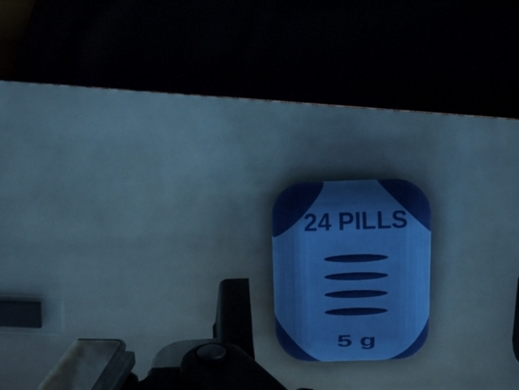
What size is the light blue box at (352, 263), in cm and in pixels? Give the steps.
Real size ≈ 5.0 cm
Opposite edges: (350, 180), (355, 360)
Size in the image = √((355 - 350)² + (360 - 180)²) = 180 px
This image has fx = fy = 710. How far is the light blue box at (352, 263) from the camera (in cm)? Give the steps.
Depth = focal length · real size / size in the image = 710 · 5.0 / 180 = 19.7 cm
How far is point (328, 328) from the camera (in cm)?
19.2
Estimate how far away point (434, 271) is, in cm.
20.9
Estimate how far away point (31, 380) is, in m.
0.223
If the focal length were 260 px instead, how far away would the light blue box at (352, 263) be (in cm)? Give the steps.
Depth = focal length · real size / size in the image = 260 · 5.0 / 180 = 7.2 cm
